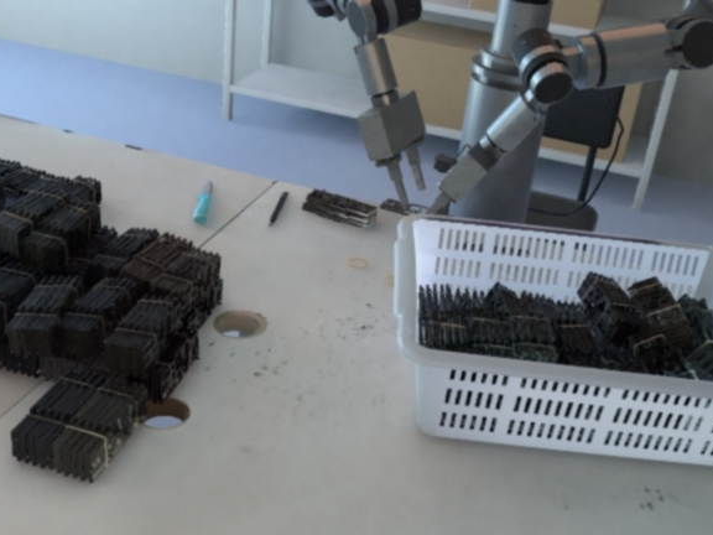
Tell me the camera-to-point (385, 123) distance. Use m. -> ~1.42 m
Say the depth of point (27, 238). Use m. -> ~1.15 m
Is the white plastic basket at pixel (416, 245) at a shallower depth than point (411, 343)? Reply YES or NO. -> NO
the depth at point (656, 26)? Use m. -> ~1.35 m
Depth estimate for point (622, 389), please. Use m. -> ~1.00 m
